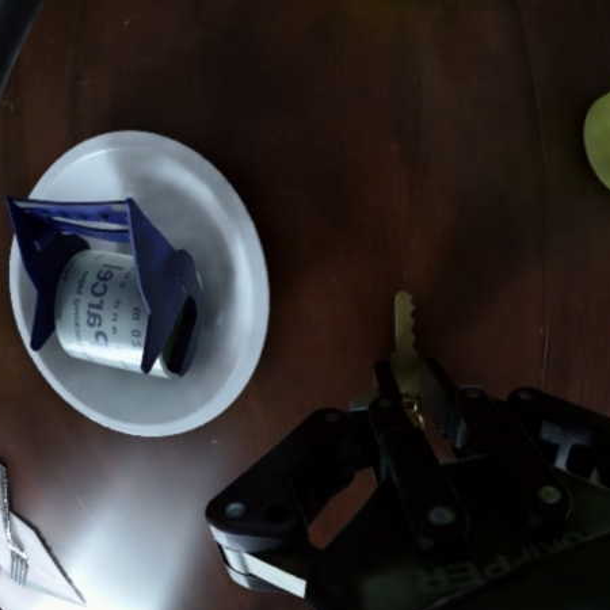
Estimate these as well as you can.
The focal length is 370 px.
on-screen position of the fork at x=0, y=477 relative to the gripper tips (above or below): below
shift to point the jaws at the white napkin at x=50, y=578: left by 35.3 cm, then down by 26.7 cm
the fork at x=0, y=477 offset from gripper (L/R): left by 32.3 cm
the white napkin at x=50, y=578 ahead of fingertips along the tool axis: 2.5 cm
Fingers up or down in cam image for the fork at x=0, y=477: down
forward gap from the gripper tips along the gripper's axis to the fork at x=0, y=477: 2.1 cm
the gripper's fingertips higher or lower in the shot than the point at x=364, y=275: lower
